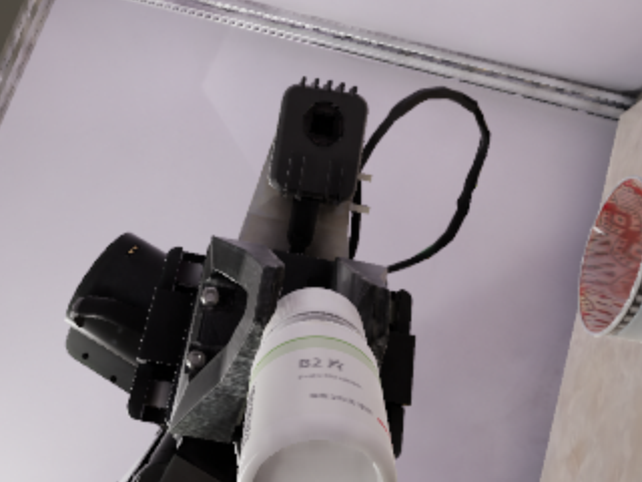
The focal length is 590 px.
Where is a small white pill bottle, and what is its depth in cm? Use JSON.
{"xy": [332, 426], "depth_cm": 10.1}
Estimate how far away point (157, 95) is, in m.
0.878
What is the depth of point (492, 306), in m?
0.765
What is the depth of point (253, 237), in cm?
25.5
